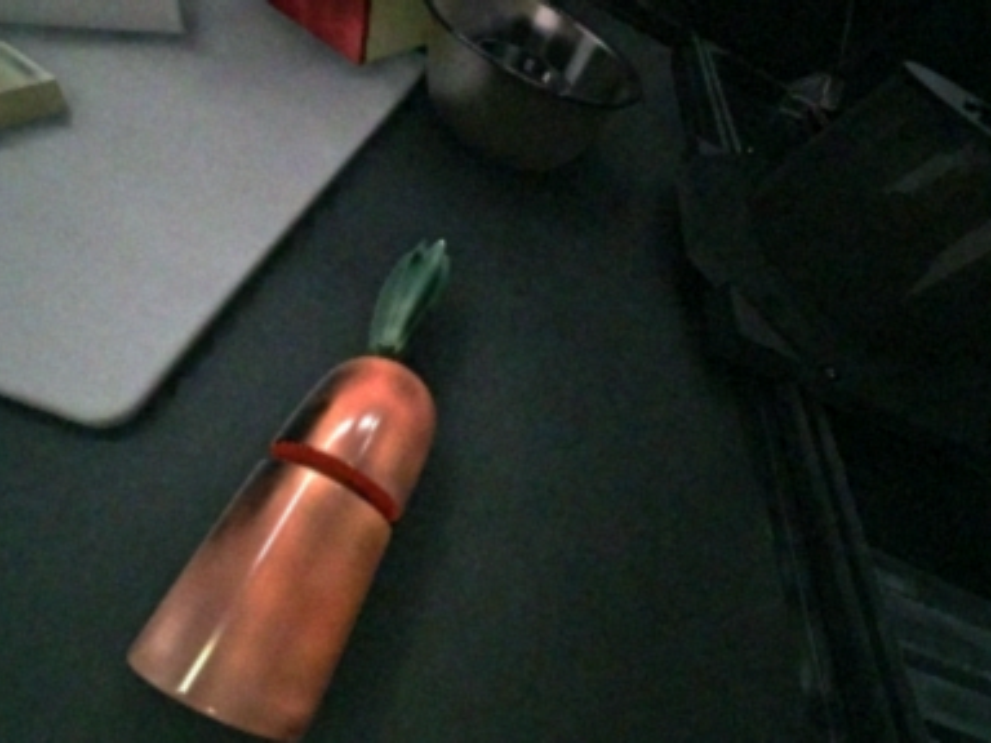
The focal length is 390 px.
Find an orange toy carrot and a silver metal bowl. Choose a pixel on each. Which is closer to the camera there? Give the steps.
Orange toy carrot: pixel (259, 661), depth ≈ 6.3 cm
Silver metal bowl: pixel (543, 119), depth ≈ 19.3 cm
Depths: 6.3 < 19.3
Closer to the camera: orange toy carrot
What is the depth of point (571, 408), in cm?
15.5
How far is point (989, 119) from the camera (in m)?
0.147
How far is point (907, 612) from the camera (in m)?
0.158
